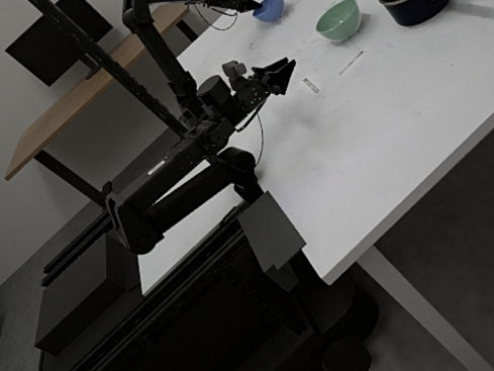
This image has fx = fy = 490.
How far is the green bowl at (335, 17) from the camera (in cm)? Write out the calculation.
Physical span ≈ 11.8 cm
Edges: (325, 37), (358, 5)
Apparent span = √((358 - 325)² + (37 - 5)²) = 46 px
Depth = focal length · physical span / apparent span = 490 · 11.8 / 46 = 125.7 cm
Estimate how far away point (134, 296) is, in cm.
127.0
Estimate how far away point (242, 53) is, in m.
1.742
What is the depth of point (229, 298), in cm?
135.8
